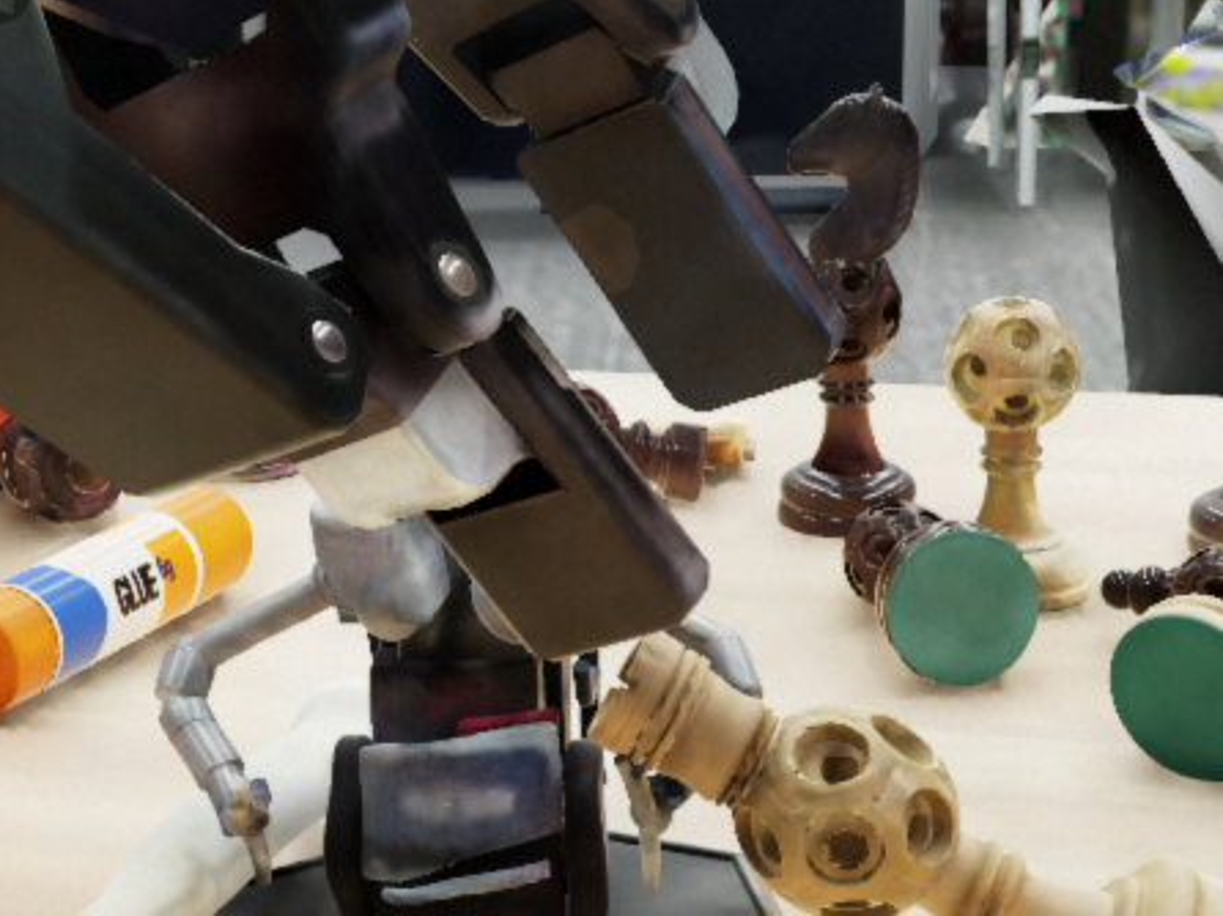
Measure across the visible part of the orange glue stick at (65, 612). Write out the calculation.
True size ≈ 2.0 cm
Edge pixels: (40, 562), (90, 663)
Size in pixels = √((90 − 40)² + (663 − 562)²) = 113 px
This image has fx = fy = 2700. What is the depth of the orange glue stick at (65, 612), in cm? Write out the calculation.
Depth = focal length × true size ÷ size in pixels = 2700 × 2.0 ÷ 113 = 47.8 cm
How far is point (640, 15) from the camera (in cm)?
27.8
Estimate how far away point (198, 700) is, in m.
0.344
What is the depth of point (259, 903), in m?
0.372
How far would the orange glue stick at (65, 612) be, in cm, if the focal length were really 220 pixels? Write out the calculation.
Depth = focal length × true size ÷ size in pixels = 220 × 2.0 ÷ 113 = 3.9 cm
